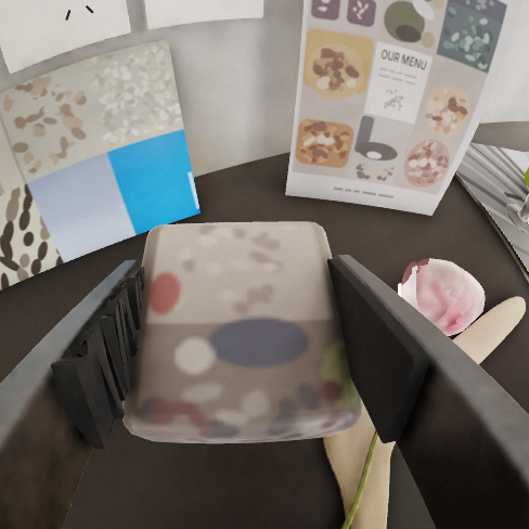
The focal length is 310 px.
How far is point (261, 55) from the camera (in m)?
0.21
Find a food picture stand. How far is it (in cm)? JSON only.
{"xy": [412, 127], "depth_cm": 18.7}
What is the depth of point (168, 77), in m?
0.18
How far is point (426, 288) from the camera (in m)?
0.16
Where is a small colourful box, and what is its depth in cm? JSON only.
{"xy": [255, 313], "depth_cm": 7.3}
